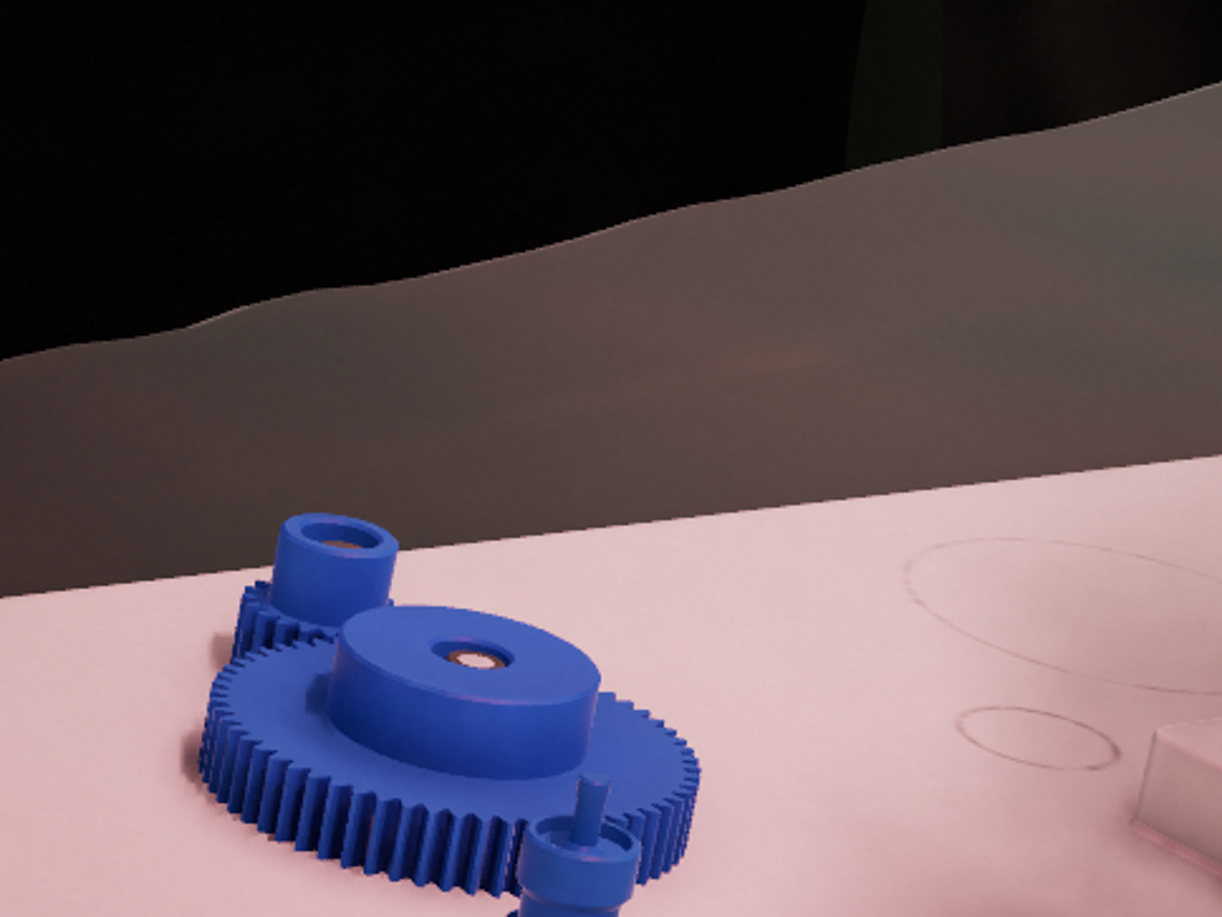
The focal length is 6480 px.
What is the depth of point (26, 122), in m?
1.73
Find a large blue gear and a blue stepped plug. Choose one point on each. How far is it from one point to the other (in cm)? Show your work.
Large blue gear: pixel (357, 721), depth ≈ 80.0 cm
Blue stepped plug: pixel (561, 855), depth ≈ 73.2 cm
Difference in the image plane ≈ 3.1 cm
Depth difference = 80.0 - 73.2 = 6.8 cm
Straight-line distance = √(difference in the image plane² + depth difference²) = √(3.1² + 6.8²) = 7.5 cm
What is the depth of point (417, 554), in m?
0.91
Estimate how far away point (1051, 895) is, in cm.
82.5
